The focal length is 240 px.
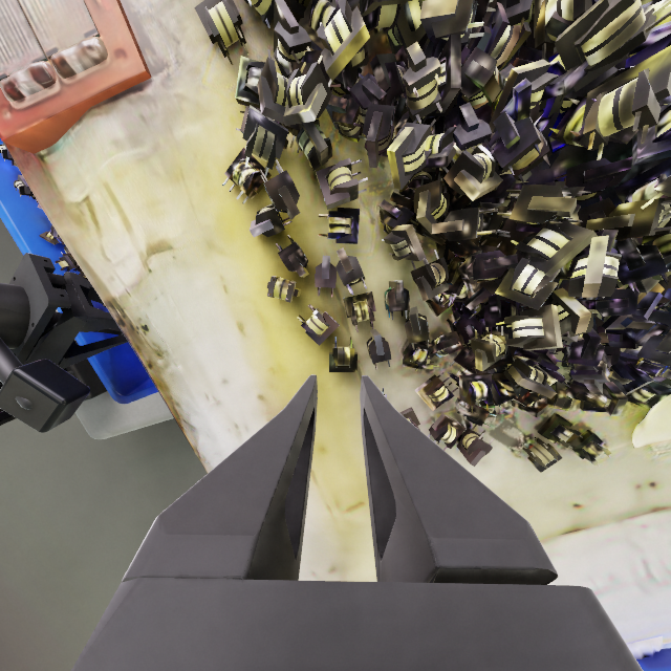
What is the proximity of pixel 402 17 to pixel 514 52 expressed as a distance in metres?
0.040

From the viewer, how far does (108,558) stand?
111.1cm

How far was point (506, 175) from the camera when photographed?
0.087 meters

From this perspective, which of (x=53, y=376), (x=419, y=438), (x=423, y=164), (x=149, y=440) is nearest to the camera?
(x=419, y=438)

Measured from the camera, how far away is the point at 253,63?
3.80 inches

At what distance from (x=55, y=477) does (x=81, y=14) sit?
5.273ft

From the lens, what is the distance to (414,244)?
9.8cm

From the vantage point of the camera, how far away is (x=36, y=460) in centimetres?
99.6

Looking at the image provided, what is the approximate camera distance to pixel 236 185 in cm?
11.4

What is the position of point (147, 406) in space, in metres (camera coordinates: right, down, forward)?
(-0.571, 0.215, 0.720)

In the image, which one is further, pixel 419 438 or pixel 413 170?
pixel 413 170

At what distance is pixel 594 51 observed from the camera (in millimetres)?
63

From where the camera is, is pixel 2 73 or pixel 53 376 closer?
pixel 2 73

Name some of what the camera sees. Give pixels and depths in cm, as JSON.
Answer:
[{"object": "coil", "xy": [396, 303], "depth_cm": 11.5}]

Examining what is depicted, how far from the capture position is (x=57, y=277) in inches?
9.07

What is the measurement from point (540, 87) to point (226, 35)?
12.0cm

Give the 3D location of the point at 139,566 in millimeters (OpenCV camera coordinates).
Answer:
(-29, 34, 35)

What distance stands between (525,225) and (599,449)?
0.142 metres
